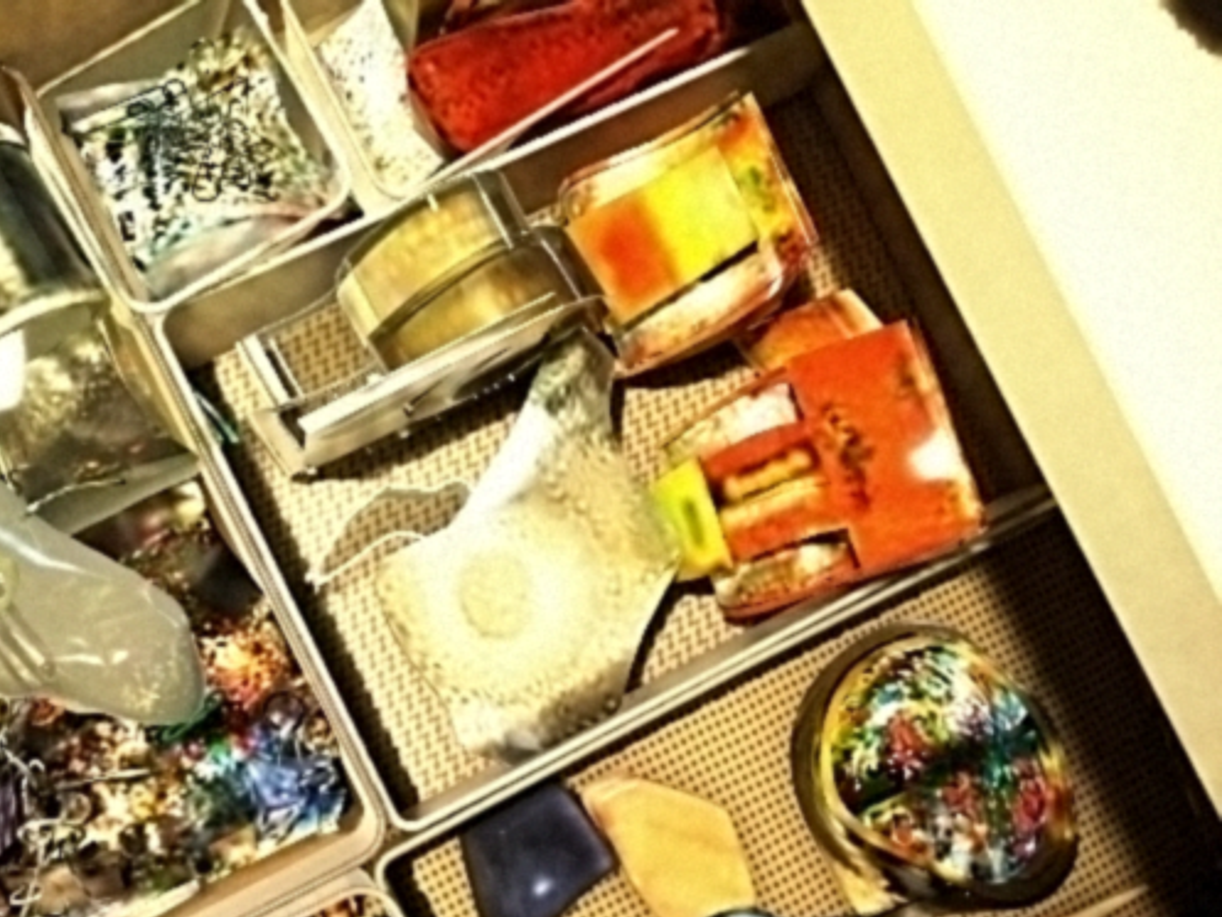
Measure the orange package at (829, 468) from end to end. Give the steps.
Physical size ~ 7.9 cm
Opposite edges: (671, 521), (953, 427)
Size in pixels = sqrt((953 - 671)**2 + (521 - 427)**2) = 297 px
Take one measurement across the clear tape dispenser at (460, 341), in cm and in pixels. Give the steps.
Physical size ~ 10.4 cm
Opposite edges: (275, 463), (585, 260)
Size in pixels = sqrt((585 - 275)**2 + (463 - 260)**2) = 371 px
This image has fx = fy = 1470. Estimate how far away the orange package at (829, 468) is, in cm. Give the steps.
Distance = focal length * physical size / size in pixels = 1470 * 7.9 / 297 = 39.1 cm
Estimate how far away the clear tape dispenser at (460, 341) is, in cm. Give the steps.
Distance = focal length * physical size / size in pixels = 1470 * 10.4 / 371 = 41.2 cm
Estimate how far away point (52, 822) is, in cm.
36.1
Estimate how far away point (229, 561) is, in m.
0.411
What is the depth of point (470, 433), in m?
0.439
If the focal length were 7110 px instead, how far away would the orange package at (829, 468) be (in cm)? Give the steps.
Distance = focal length * physical size / size in pixels = 7110 * 7.9 / 297 = 189.1 cm
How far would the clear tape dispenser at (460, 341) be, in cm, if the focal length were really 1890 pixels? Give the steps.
Distance = focal length * physical size / size in pixels = 1890 * 10.4 / 371 = 53.0 cm
